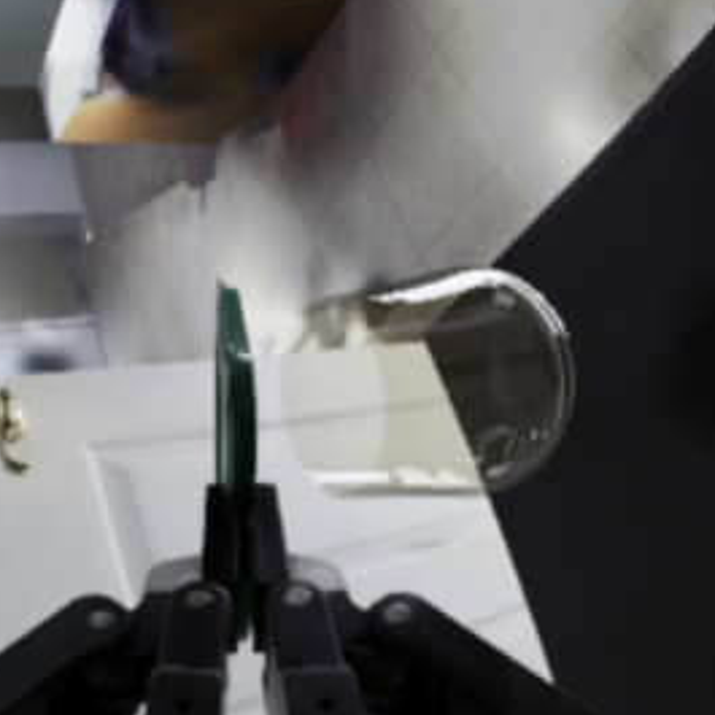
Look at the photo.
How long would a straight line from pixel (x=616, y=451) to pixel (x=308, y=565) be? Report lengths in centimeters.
17.4 centimetres.
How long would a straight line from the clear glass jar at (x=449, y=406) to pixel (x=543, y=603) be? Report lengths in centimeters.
13.7 centimetres.
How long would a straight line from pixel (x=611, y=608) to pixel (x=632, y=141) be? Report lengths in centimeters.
18.6 centimetres.
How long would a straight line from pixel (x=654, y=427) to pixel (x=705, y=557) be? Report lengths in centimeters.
5.3 centimetres.
